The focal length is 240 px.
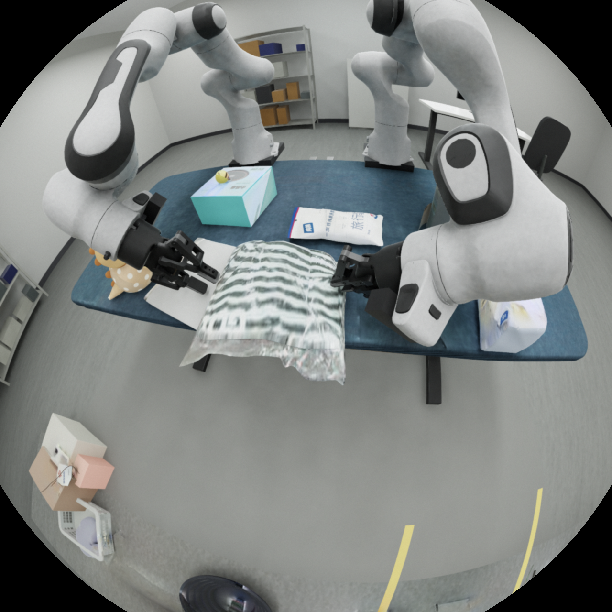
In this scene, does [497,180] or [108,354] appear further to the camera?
[108,354]

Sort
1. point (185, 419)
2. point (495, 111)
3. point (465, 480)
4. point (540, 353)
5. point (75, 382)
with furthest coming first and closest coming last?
point (75, 382)
point (185, 419)
point (465, 480)
point (540, 353)
point (495, 111)

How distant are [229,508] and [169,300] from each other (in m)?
0.96

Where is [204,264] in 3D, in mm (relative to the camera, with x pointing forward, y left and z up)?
(373, 166, 69)

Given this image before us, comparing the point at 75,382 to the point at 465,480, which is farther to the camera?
the point at 75,382

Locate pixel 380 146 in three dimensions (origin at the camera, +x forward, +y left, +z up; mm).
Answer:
(654, -245, 523)

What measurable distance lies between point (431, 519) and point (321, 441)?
643mm

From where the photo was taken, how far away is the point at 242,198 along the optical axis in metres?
0.50

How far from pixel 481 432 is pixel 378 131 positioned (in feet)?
4.34

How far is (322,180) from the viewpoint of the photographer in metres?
0.68

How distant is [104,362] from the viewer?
48.06 inches

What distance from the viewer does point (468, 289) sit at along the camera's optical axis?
0.19 m

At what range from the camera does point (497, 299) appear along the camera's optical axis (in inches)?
6.78

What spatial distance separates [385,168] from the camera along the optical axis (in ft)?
2.33

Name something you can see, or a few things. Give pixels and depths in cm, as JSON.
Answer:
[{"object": "white packet", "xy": [322, 228], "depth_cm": 48.6}]

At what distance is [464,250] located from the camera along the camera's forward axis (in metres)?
0.18

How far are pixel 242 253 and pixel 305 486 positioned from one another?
0.94 metres

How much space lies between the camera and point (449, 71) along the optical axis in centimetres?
17.3
